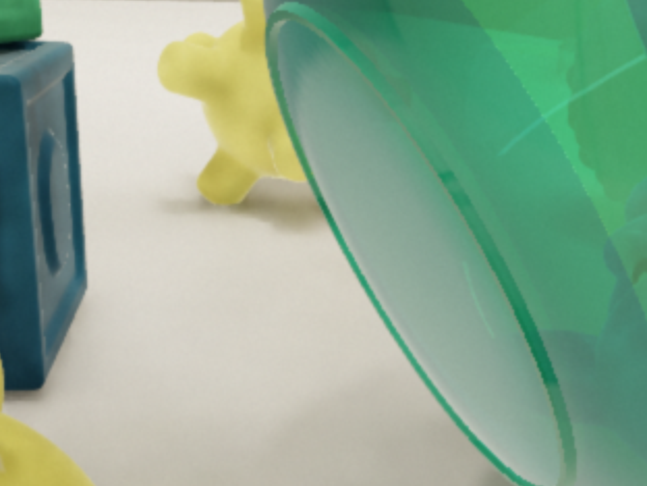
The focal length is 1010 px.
If I'm looking through this camera, how far away is pixel column 108, row 358?
Answer:
200 millimeters
Which of the two, pixel column 287, row 248 or pixel column 7, row 266, is further from the camera?
Answer:
pixel column 287, row 248
How far is pixel column 152, row 343 from where the picture was taken?
Answer:
208 millimeters
What's farther from the viewpoint: pixel column 19, row 152 or pixel column 156, row 329?
Answer:
pixel column 156, row 329
Camera-to-pixel column 233, row 312 range?
Answer:
225 millimeters
